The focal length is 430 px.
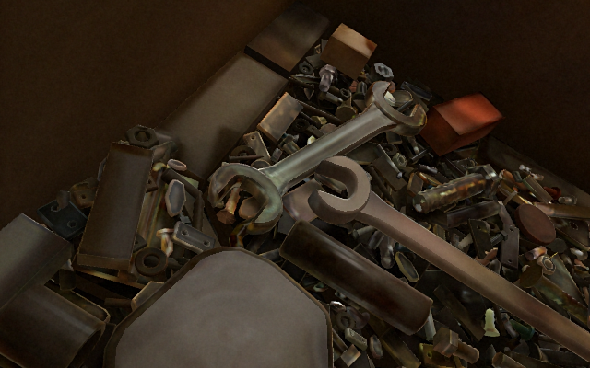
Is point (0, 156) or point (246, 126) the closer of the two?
point (0, 156)

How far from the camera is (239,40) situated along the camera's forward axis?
19.9 centimetres

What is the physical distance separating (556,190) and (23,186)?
0.778 feet

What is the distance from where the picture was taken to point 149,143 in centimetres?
13.9

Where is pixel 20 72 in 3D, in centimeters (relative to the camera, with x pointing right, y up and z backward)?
(-5.5, 2.2, -8.6)

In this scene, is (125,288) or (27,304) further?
(125,288)

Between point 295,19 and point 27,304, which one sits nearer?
point 27,304

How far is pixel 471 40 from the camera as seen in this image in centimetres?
22.9

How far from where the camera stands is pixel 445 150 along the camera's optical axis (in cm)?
21.1

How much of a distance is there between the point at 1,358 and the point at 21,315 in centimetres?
1.8

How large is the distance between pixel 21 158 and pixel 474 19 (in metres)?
0.21

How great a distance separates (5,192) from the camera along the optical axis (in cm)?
10.5

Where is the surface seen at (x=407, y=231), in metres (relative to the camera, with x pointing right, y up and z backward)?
(0.039, -0.017, -0.152)

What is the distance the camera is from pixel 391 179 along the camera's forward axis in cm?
18.4

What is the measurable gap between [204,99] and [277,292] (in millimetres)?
96

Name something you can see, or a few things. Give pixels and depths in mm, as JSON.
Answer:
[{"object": "thick bolt", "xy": [470, 186], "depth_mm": 183}, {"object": "dark brown block", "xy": [127, 183], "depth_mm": 120}, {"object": "long spanner", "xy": [370, 202], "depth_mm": 154}, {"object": "double ended wrench", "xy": [277, 179], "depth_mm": 153}, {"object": "small bolt", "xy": [328, 75], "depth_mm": 201}, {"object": "orange block", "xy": [466, 120], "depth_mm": 213}]

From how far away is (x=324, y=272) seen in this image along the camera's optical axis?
0.13 metres

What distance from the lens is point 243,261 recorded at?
0.11 meters
